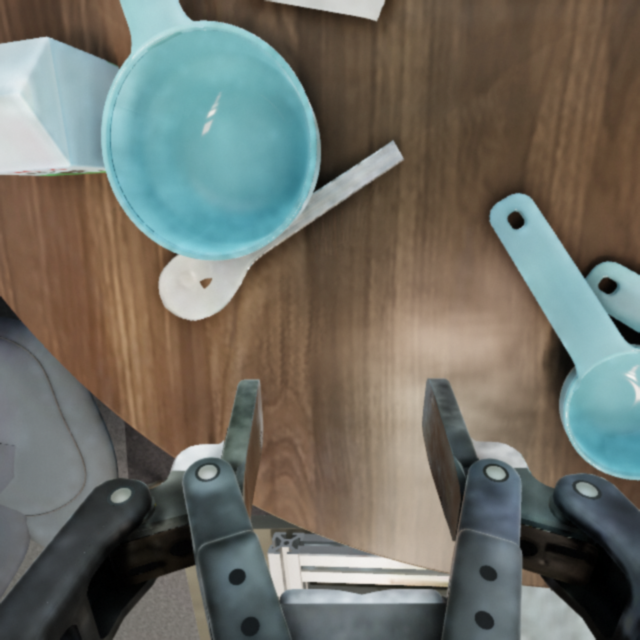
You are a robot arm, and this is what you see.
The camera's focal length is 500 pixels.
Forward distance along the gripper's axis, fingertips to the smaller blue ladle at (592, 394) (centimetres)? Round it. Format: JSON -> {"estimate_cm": 8}
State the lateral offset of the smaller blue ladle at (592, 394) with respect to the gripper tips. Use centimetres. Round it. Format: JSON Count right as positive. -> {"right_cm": 13}
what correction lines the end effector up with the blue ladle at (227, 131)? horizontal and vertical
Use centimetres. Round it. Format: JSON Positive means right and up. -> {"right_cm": -5, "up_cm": 7}
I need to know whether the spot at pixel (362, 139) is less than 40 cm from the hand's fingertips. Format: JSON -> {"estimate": true}
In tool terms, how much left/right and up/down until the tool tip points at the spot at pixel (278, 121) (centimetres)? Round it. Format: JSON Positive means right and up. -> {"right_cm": -3, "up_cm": 7}
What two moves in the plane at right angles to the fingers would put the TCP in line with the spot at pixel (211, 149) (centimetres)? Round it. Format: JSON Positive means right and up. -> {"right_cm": -6, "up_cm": 6}
